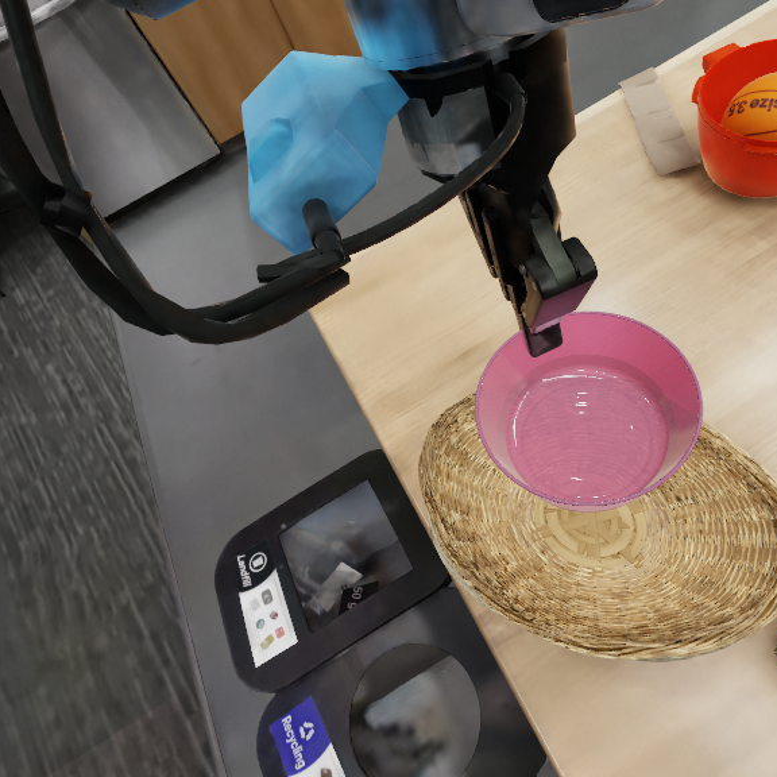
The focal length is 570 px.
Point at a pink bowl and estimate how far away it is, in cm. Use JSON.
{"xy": [613, 433], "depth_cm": 34.0}
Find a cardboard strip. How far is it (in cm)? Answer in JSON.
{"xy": [652, 131], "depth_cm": 61.8}
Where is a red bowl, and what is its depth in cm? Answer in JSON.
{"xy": [738, 162], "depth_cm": 50.6}
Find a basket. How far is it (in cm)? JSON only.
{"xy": [590, 538], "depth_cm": 40.2}
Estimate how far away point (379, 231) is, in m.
0.159
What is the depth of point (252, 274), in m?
2.125
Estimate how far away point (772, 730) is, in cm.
35.4
